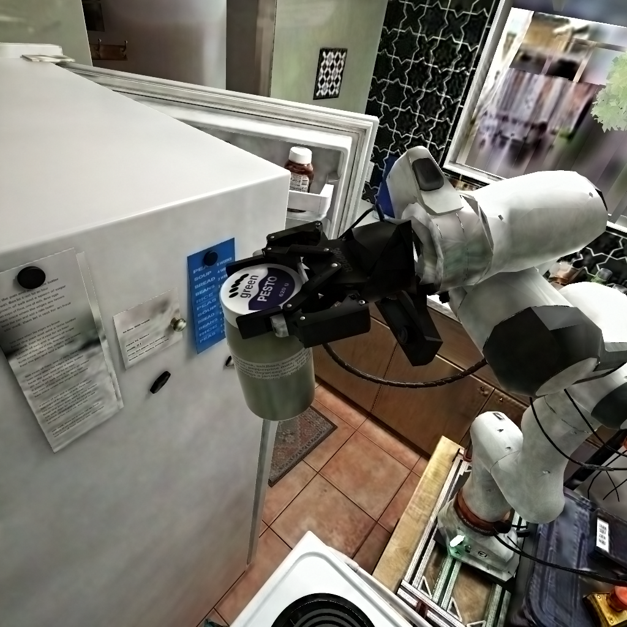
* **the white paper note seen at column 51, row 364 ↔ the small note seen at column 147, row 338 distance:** 11.6 cm.
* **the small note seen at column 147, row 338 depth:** 51.6 cm.
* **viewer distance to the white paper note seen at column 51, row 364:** 42.0 cm.
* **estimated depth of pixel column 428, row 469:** 128.7 cm.
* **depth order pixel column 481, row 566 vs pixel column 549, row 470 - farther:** Pixel column 481, row 566.
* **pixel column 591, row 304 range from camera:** 51.6 cm.
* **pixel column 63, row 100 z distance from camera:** 67.6 cm.
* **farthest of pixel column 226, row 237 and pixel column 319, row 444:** Pixel column 319, row 444.
